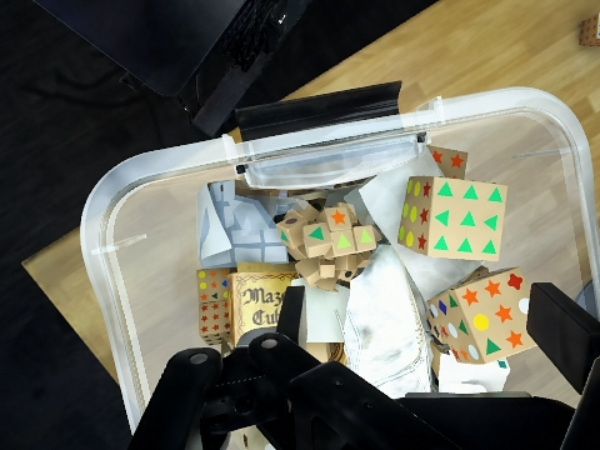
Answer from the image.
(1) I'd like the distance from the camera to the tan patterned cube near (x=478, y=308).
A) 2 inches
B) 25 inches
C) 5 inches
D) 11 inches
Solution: D
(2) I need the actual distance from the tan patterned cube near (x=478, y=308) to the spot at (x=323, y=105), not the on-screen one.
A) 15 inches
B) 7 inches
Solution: B
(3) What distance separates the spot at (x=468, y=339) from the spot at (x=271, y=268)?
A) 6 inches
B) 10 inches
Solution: A
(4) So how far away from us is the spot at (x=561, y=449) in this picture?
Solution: 3 inches
